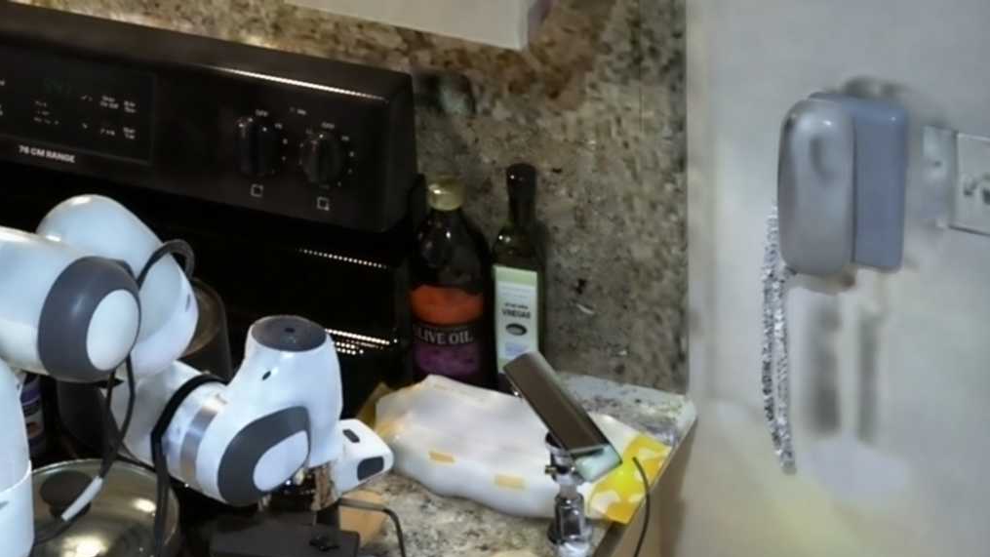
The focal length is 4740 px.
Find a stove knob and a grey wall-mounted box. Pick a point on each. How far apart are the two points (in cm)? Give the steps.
Stove knob: at (329, 157), depth ≈ 473.7 cm
Grey wall-mounted box: at (823, 160), depth ≈ 456.6 cm
Offset in the image plane ≈ 47.9 cm
Depth offset = 473.7 - 456.6 = 17.1 cm
Total distance = √(offset in the image plane² + depth offset²) = √(47.9² + 17.1²) = 50.9 cm
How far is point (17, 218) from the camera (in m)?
4.974
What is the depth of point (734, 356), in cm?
484.2
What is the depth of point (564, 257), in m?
4.832
